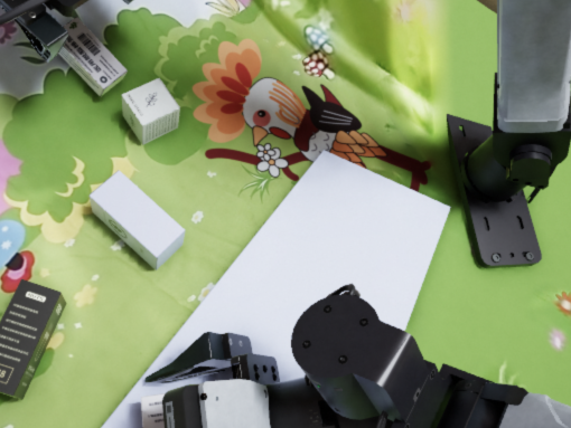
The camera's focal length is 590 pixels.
**Question:** Let me know the depth of the white cube box located at column 147, row 116. I need it in centimetres. Leave out the unit.
**Answer:** 54.7

**Question:** please estimate depth for point column 45, row 324
I need it in centimetres. Leave out the unit.
**Answer:** 46.3

**Question:** What's the camera's distance to point column 194, row 298? I need it in centimetres. Leave out the unit.
**Answer:** 53.3

**Question:** In terms of distance from the camera, does the black box located at column 13, row 339 exceed point column 194, row 190?
**Answer:** no

**Question:** What's the z-distance of point column 112, row 378 from the camera? I need it in centimetres. Leave out the unit.
**Answer:** 49.6

**Question:** Quick one: point column 466, row 30 or point column 19, row 7, which is farther out from the camera?
**Answer:** point column 466, row 30

**Question:** Is point column 410, row 74 less than 100 cm from the camera?
**Answer:** yes

